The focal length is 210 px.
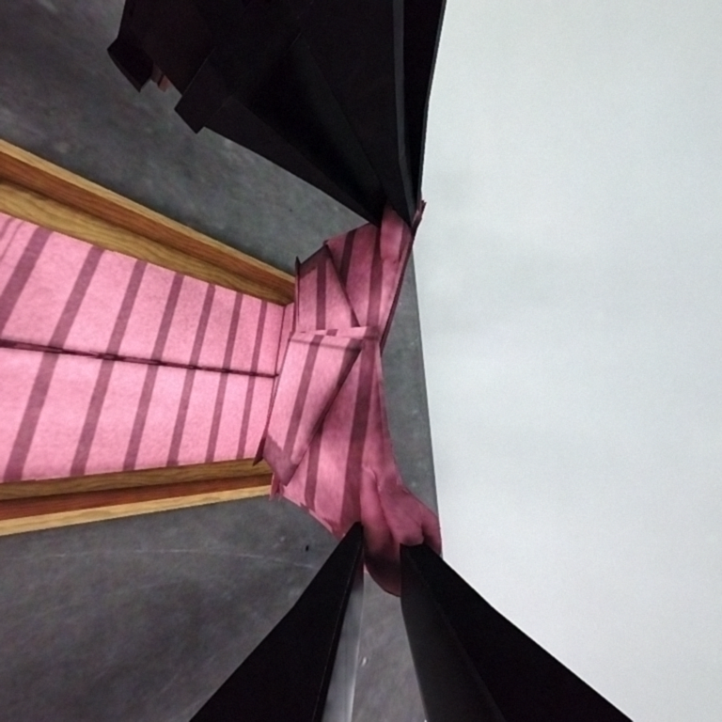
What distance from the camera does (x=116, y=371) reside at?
0.169m

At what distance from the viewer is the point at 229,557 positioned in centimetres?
21.3

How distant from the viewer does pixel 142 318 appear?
7.18 inches

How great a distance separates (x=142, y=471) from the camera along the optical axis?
0.179 metres

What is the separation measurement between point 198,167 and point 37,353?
0.229 metres

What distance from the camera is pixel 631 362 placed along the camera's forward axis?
245 millimetres

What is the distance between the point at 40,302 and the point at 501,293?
502 mm

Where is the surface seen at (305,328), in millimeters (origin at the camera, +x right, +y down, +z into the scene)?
(-36, -21, 136)

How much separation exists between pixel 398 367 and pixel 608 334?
0.277 metres

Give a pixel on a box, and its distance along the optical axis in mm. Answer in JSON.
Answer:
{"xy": [118, 217], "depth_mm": 175}

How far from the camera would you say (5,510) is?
12.9cm

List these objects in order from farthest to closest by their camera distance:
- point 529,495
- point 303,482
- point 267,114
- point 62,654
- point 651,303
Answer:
point 529,495, point 651,303, point 62,654, point 303,482, point 267,114

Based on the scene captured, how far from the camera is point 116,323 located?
0.565ft

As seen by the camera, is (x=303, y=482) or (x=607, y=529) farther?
(x=607, y=529)

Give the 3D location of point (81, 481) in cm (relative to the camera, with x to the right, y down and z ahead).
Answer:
(-21.0, 9.1, 15.9)

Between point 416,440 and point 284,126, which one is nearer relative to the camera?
point 284,126

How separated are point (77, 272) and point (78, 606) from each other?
24.9 cm

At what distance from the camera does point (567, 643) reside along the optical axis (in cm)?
28.9
